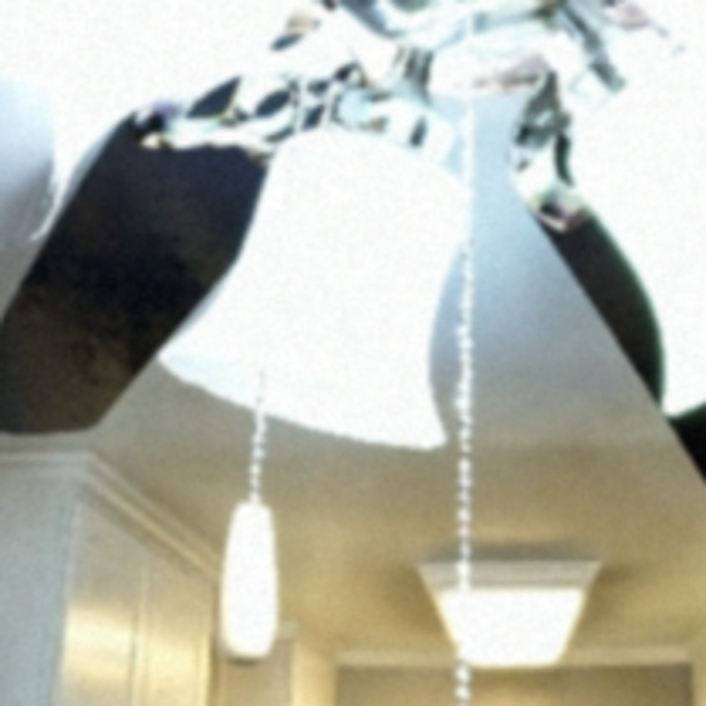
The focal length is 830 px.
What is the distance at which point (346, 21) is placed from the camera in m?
0.367

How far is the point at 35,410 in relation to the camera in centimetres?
73.8

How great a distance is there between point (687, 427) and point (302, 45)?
46.6cm

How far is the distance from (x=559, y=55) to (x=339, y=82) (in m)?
0.110

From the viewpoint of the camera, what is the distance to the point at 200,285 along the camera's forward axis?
591mm

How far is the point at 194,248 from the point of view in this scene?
1.791 feet

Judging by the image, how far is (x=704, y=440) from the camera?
68.6 cm

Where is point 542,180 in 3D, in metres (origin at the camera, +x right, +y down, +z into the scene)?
(0.100, -0.095, 0.437)

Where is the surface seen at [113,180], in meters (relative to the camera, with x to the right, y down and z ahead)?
(-0.139, -0.101, 0.466)

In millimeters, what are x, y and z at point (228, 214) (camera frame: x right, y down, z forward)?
(-79, -87, 517)

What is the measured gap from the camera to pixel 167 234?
0.526 metres

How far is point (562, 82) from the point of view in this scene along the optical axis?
0.388m

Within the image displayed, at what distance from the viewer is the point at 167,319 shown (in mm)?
628

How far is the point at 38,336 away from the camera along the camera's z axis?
0.615 m
